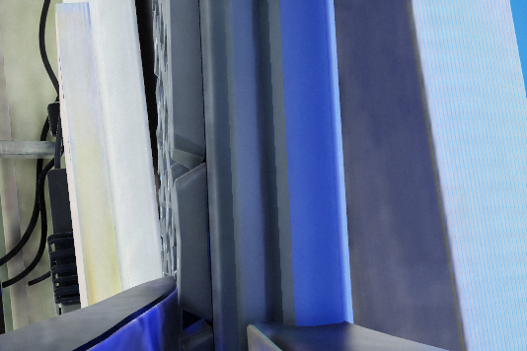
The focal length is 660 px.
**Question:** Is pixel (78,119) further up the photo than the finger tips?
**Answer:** yes

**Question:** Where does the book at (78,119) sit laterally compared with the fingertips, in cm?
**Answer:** 6.3 to the left

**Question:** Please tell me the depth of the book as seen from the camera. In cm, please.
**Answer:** 32.3

